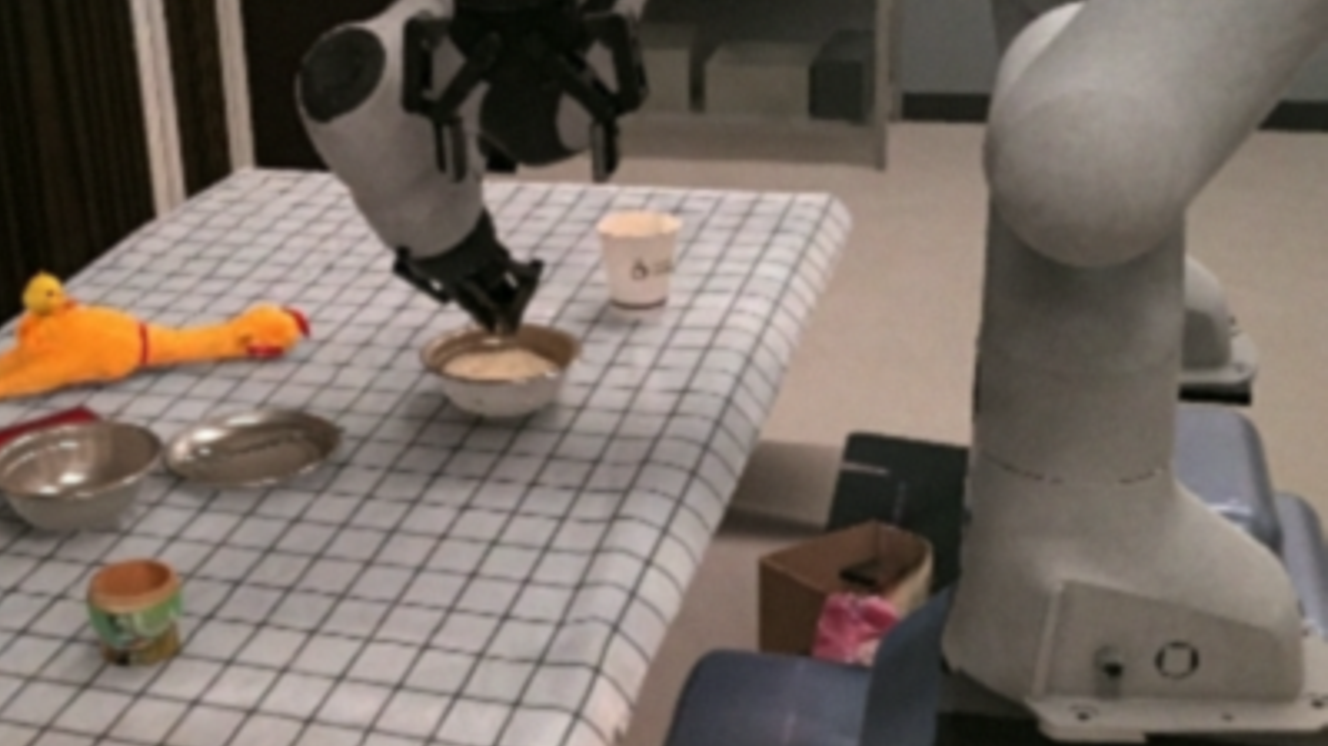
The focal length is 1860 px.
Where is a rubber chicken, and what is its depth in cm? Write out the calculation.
Position in the image: (118, 341)
Edges: (109, 310), (120, 376)
Span in the image = √((120 − 109)² + (376 − 310)²) = 67 px
Real span ≈ 5.8 cm
Distance from the camera = focal length × real span ÷ span in the image = 1860 × 5.8 ÷ 67 = 161.0 cm
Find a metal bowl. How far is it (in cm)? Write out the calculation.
Position in the image: (507, 394)
Edges: (429, 369), (568, 369)
Span in the image = 568 − 429 = 139 px
Real span ≈ 11.2 cm
Distance from the camera = focal length × real span ÷ span in the image = 1860 × 11.2 ÷ 139 = 149.9 cm
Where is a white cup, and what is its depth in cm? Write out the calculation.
Position in the image: (630, 278)
Edges: (639, 209), (639, 319)
Span in the image = 319 − 209 = 110 px
Real span ≈ 10.6 cm
Distance from the camera = focal length × real span ÷ span in the image = 1860 × 10.6 ÷ 110 = 179.2 cm
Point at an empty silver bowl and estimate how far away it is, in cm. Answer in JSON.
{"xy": [54, 477], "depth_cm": 142.3}
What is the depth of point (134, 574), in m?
1.208
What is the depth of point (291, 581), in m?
1.272
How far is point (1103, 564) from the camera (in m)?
1.044
